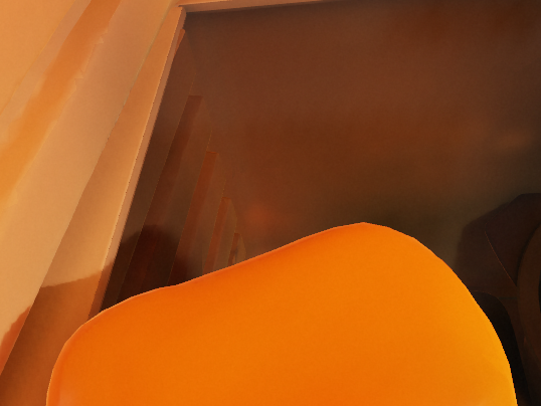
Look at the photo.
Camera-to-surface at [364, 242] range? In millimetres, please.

117

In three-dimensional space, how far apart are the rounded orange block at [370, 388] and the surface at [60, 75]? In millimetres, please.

143

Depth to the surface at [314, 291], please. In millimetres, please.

108

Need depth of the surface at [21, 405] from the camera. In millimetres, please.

139

